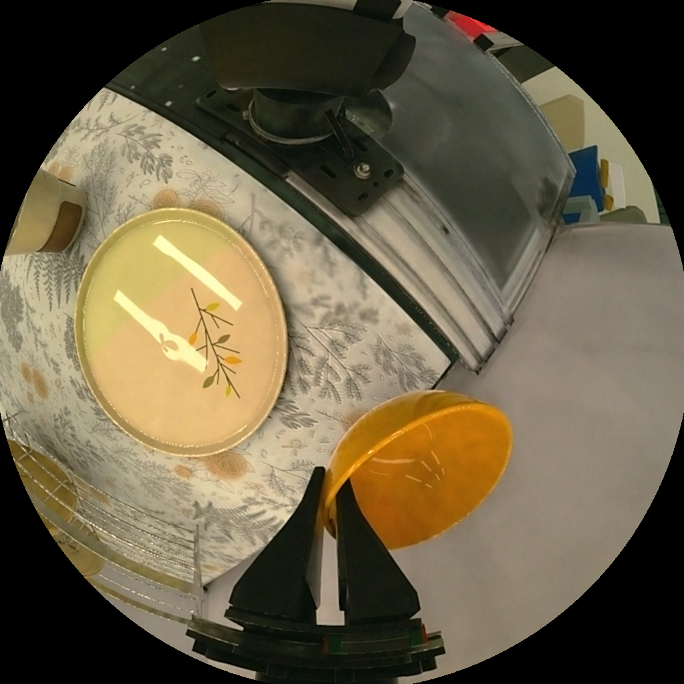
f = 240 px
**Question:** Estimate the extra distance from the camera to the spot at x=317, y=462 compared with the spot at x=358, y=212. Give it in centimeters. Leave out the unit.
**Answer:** 5.4

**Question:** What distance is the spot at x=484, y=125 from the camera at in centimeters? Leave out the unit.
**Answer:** 17.6

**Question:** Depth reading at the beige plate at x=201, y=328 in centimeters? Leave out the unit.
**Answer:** 16.0

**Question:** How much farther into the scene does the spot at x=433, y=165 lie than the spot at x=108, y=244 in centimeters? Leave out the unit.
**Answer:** 6.2

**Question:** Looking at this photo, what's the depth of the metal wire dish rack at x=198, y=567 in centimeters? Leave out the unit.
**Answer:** 15.1

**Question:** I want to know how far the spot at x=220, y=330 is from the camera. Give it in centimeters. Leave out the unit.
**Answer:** 16.4

